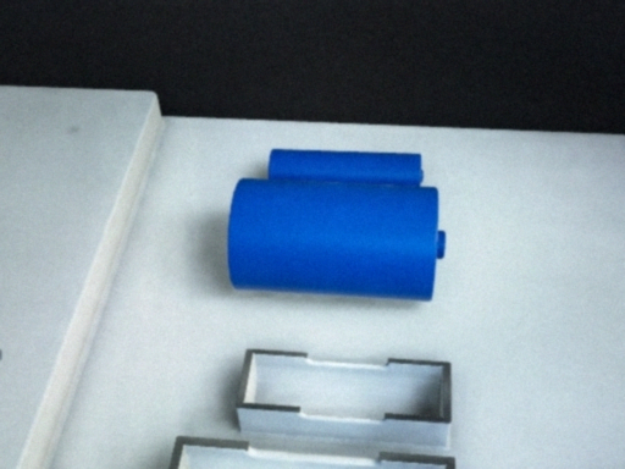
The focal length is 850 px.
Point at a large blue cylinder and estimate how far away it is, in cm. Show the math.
Pixel: (299, 252)
Edges: (228, 232), (445, 245)
Apparent span = √((445 − 228)² + (245 − 232)²) = 217 px
Physical span ≈ 6.2 cm
Distance from the camera = focal length × physical span ÷ apparent span = 850 × 6.2 ÷ 217 = 24.3 cm
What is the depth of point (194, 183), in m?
0.292
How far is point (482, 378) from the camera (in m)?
0.235
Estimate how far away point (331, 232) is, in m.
0.233
